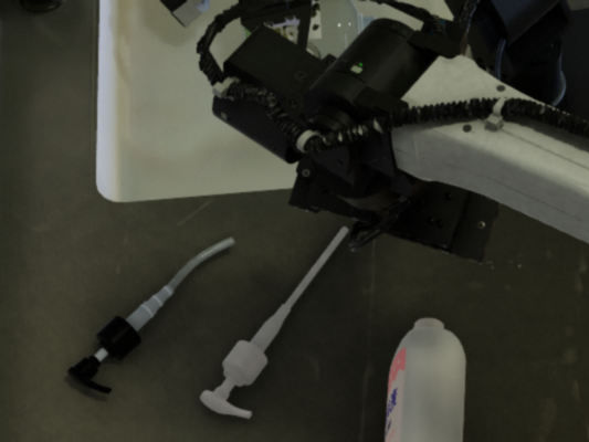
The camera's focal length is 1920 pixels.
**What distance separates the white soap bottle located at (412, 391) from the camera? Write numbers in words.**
one hundred thirty-nine centimetres

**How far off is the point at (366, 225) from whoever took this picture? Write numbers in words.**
one hundred twenty-four centimetres

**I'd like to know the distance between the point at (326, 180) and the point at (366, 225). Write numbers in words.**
eight centimetres

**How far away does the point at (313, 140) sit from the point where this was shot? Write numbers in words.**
one hundred nine centimetres

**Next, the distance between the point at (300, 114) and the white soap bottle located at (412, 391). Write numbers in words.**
thirty-one centimetres

